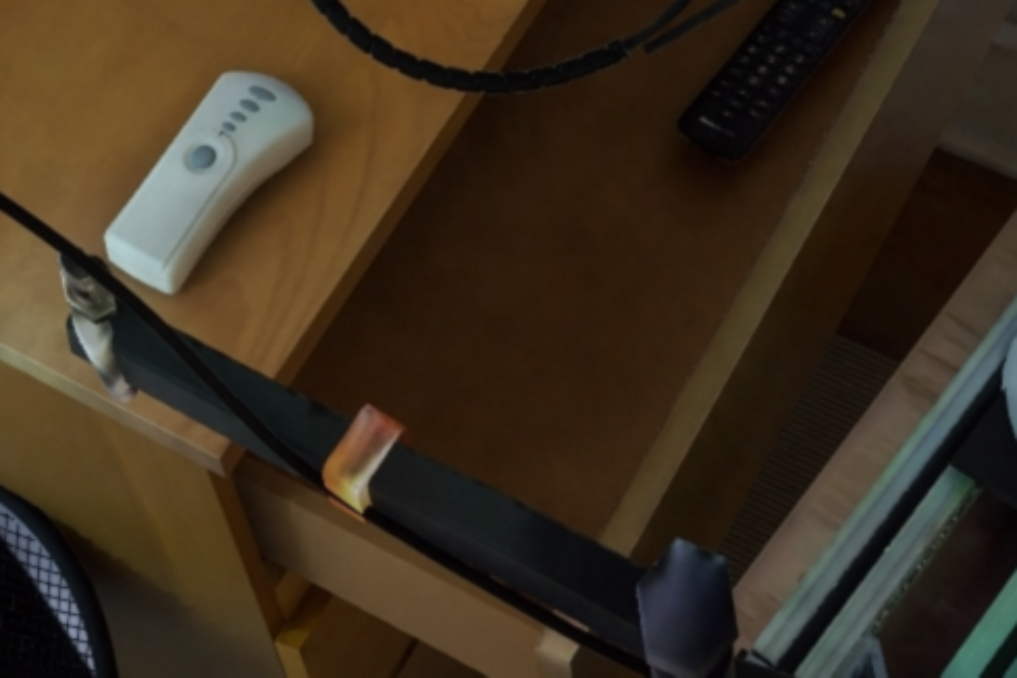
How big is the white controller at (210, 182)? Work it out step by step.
Physical size ≈ 13.6 cm
Edge pixels: (139, 280), (285, 83)
Size in pixels = √((285 − 139)² + (280 − 83)²) = 245 px
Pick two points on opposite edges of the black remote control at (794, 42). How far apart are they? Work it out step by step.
Physical size ≈ 5.1 cm
Edge pixels: (762, 16), (819, 63)
Size in pixels = √((819 − 762)² + (63 − 16)²) = 74 px
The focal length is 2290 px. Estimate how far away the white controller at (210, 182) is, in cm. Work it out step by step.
Depth = focal length × physical size / size in pixels = 2290 × 13.6 / 245 = 127.1 cm
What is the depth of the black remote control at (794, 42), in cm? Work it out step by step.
Depth = focal length × physical size / size in pixels = 2290 × 5.1 / 74 = 157.8 cm
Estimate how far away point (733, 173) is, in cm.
147.9
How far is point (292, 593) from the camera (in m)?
1.40
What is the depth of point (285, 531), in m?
1.31
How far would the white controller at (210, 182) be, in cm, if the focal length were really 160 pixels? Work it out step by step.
Depth = focal length × physical size / size in pixels = 160 × 13.6 / 245 = 8.9 cm
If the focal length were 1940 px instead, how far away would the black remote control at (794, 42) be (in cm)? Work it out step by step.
Depth = focal length × physical size / size in pixels = 1940 × 5.1 / 74 = 133.7 cm
